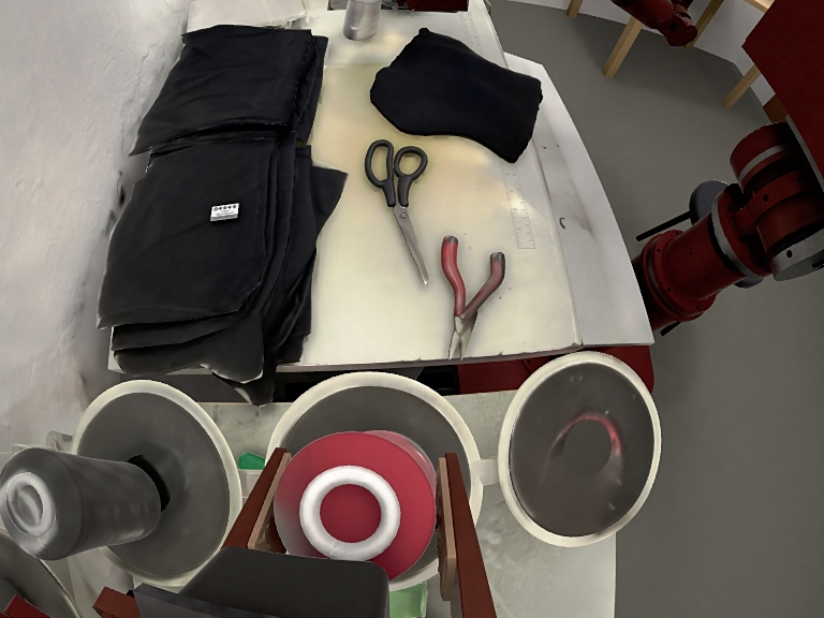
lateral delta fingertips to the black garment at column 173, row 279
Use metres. left: 0.206 meters
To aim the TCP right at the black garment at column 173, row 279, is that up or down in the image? up
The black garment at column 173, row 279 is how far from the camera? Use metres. approx. 0.319 meters
